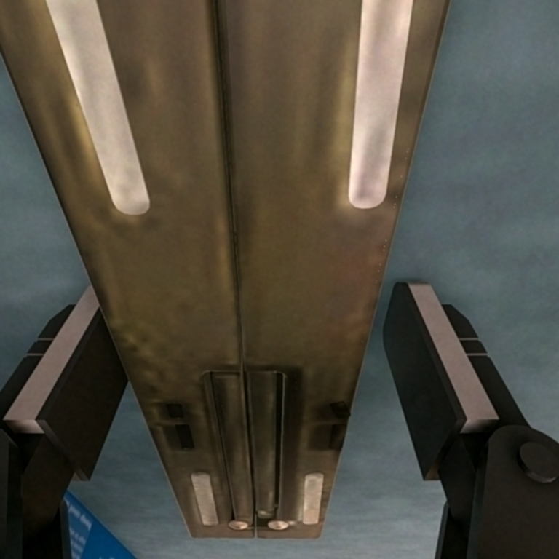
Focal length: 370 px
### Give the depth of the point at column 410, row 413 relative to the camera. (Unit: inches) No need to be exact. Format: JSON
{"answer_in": 3}

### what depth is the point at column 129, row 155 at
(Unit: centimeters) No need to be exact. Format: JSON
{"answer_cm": 5}

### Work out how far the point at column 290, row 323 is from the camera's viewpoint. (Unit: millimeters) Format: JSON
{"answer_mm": 76}

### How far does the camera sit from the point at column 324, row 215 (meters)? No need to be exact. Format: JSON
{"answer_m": 0.06}

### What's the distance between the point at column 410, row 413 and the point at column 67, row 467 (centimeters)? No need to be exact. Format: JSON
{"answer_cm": 7}

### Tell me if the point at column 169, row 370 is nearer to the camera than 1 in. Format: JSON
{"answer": false}

